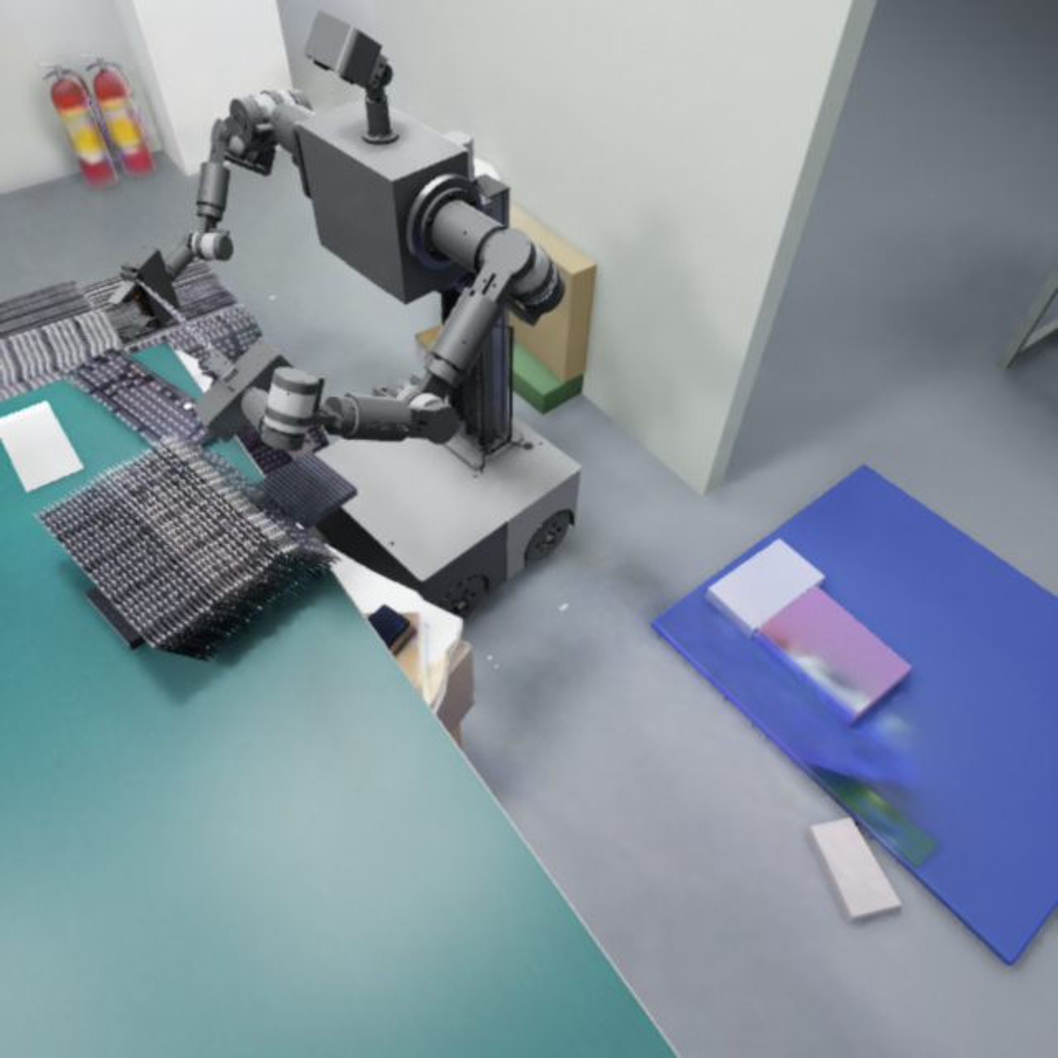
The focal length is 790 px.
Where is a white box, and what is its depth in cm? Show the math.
Location: (862, 868)
Edges: (828, 880), (874, 857)
Apparent size = sqrt((874 - 828)^2 + (880 - 857)^2) = 51 px
Physical size: about 12.0 cm
Distance from the camera = focal length * physical size / apparent size = 790 * 12.0 / 51 = 185.9 cm
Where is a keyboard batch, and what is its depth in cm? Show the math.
Location: (108, 549)
Edges: (54, 501), (228, 647)
Apparent size = sqrt((228 - 54)^2 + (647 - 501)^2) = 227 px
Physical size: about 38.6 cm
Distance from the camera = focal length * physical size / apparent size = 790 * 38.6 / 227 = 134.3 cm
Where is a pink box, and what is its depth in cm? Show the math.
Location: (829, 655)
Edges: (785, 608), (881, 698)
Apparent size = sqrt((881 - 785)^2 + (698 - 608)^2) = 132 px
Physical size: about 33.0 cm
Distance from the camera = focal length * physical size / apparent size = 790 * 33.0 / 132 = 197.5 cm
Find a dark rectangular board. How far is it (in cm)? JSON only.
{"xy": [290, 523], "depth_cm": 140.1}
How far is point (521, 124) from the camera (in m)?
2.43
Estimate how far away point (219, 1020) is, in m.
0.98
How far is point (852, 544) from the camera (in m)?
2.41
